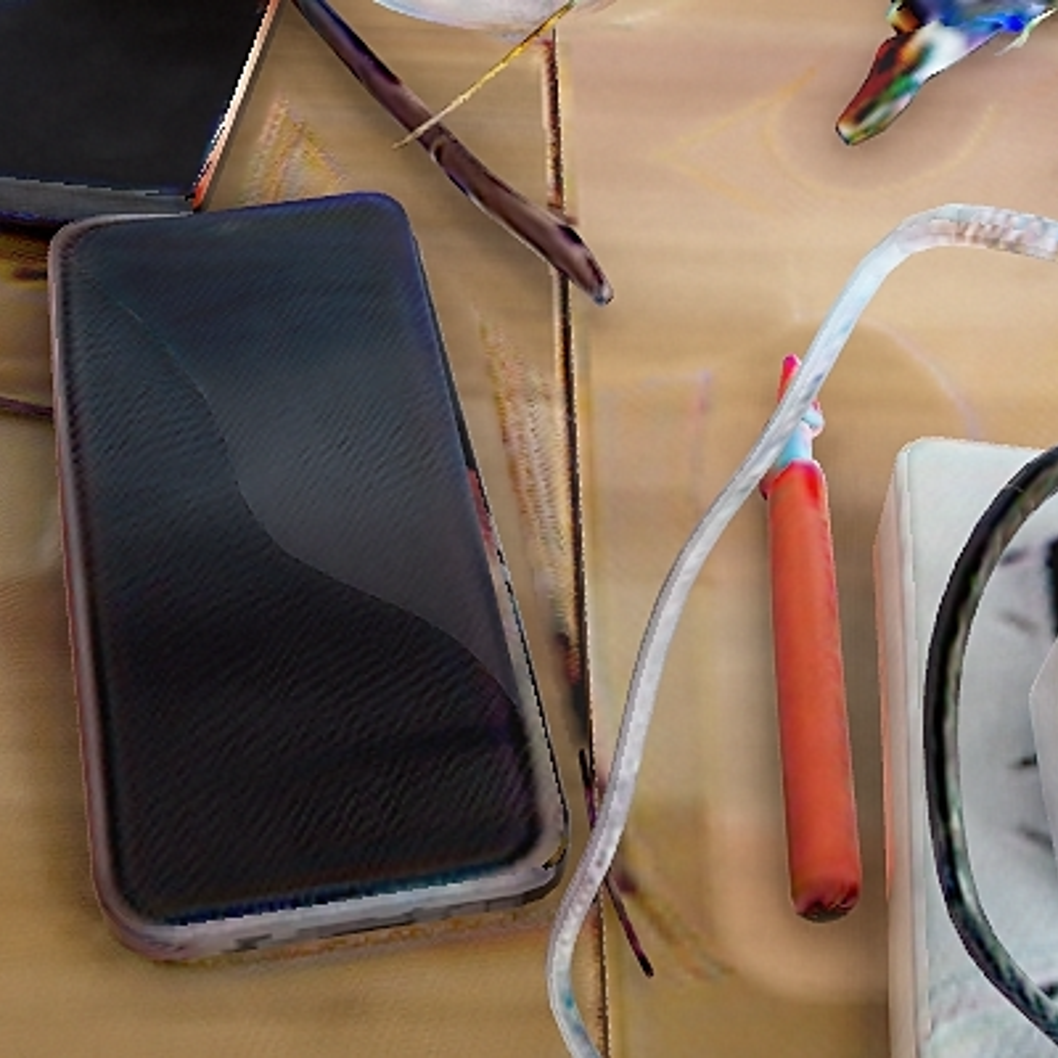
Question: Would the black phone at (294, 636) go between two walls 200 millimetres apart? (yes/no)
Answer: yes

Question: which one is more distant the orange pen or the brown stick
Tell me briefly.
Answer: I'd go with the brown stick.

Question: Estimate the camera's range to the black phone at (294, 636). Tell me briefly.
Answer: It's roughly 370 millimetres from the lens.

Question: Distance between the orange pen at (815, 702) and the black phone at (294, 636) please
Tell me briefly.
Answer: My estimate is 94 millimetres.

